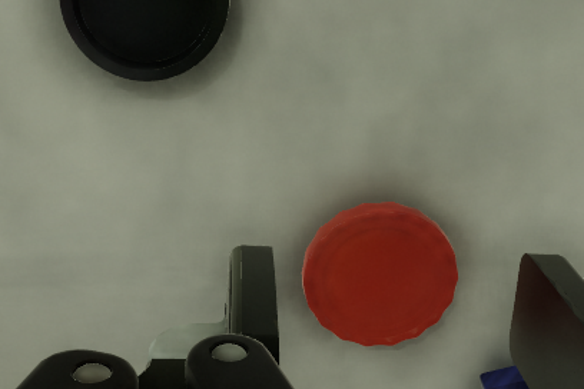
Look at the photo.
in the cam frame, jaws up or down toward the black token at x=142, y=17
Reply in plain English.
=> Looks like up.
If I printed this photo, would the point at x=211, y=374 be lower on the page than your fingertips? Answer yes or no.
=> Yes.
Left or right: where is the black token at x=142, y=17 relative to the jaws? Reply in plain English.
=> I'd say left.
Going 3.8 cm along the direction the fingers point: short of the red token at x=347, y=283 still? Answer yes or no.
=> no
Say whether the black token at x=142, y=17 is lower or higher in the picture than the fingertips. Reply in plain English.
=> In the picture, the black token at x=142, y=17 appears higher than the fingertips.
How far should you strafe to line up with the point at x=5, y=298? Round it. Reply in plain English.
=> Roughly 8 cm to the left for the point at x=5, y=298.
